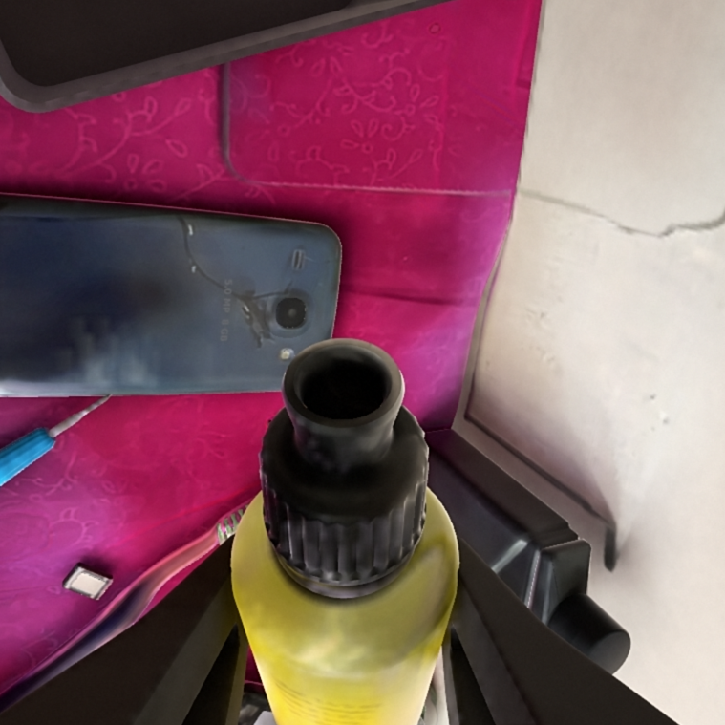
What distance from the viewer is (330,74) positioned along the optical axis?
0.748 feet

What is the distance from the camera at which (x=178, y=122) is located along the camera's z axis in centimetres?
21.4

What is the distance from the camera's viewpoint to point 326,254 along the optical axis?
24.1cm

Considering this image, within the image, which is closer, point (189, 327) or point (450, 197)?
point (189, 327)

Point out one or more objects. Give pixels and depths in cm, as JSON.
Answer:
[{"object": "blue screwdriver", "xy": [30, 442], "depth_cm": 21.8}]

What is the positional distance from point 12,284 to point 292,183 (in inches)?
3.85

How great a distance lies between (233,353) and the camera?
0.240 m

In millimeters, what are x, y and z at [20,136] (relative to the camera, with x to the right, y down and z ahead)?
(-103, -68, 197)

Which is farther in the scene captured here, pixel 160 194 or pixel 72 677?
pixel 160 194

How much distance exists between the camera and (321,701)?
0.320 feet

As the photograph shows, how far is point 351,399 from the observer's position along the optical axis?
7.2 centimetres

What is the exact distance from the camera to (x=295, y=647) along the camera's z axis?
0.087 metres

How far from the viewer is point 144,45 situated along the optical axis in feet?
0.653

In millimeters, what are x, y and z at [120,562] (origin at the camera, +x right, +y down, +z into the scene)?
(-97, 80, 264)

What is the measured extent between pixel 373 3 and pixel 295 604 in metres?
0.182

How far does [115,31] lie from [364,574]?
18.4 cm

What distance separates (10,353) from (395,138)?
0.153 meters
